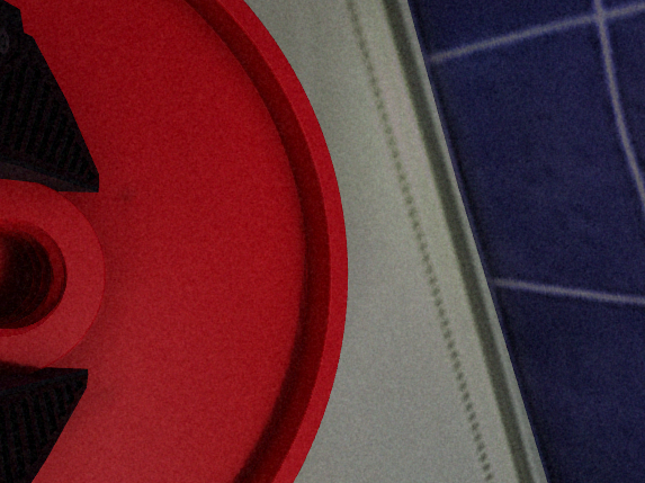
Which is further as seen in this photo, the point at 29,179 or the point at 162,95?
the point at 162,95

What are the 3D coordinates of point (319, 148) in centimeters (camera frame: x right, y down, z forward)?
(-0.1, -2.7, 25.0)

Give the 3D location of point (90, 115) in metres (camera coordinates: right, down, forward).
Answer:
(-0.060, -0.033, 0.227)

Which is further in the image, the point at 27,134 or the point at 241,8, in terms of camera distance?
the point at 241,8

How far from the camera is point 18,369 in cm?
18.8

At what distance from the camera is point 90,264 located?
0.197 meters

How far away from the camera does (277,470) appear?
0.241 meters

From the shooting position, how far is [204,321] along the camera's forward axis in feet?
0.799

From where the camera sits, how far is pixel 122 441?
0.755 feet

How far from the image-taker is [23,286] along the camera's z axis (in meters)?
0.214

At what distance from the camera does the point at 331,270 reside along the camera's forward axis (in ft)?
0.825

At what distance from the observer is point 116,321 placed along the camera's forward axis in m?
0.230

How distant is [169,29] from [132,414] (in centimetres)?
10.4

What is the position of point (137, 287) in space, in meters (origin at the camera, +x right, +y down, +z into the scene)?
(-0.049, 0.012, 0.233)

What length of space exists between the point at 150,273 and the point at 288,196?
0.048m

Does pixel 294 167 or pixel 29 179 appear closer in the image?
pixel 29 179

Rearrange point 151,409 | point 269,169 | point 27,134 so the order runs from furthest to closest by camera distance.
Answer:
point 269,169, point 151,409, point 27,134

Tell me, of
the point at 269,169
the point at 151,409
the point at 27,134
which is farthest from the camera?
the point at 269,169

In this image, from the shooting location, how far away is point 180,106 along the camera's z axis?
241 millimetres

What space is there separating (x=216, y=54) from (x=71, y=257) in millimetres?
81

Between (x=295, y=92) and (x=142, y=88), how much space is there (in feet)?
0.138

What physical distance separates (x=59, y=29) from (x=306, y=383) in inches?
4.57
